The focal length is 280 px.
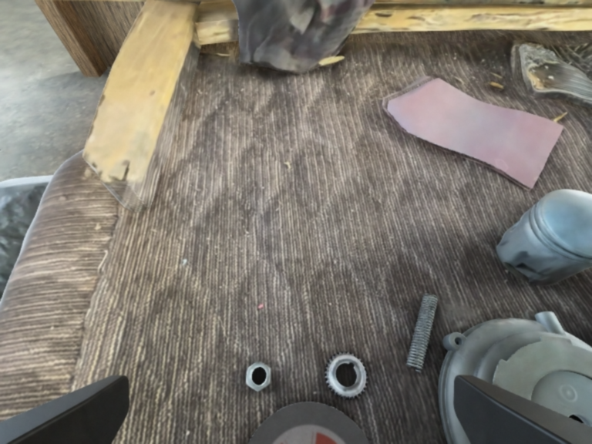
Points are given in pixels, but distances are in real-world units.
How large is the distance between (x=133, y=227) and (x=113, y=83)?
0.526 ft

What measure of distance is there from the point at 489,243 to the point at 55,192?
0.445 m

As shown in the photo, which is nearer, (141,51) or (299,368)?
(299,368)

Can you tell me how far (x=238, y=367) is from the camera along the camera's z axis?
23.4 cm

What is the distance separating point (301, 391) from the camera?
22.2 centimetres

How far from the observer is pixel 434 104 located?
0.364 m

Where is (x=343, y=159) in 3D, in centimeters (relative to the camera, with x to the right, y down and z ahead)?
(5.6, -7.4, 33.7)

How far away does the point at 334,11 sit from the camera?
0.359 m

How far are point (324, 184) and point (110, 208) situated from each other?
224 mm

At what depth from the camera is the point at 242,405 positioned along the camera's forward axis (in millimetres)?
220

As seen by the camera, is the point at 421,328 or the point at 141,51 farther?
the point at 141,51

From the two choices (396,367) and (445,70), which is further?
(445,70)

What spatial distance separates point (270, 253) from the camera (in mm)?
284

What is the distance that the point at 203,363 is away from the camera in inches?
9.19

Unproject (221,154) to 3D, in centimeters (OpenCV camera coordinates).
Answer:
(-9.0, -8.2, 34.3)

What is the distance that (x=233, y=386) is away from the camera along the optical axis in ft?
0.744

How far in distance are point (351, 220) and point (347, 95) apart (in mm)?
190
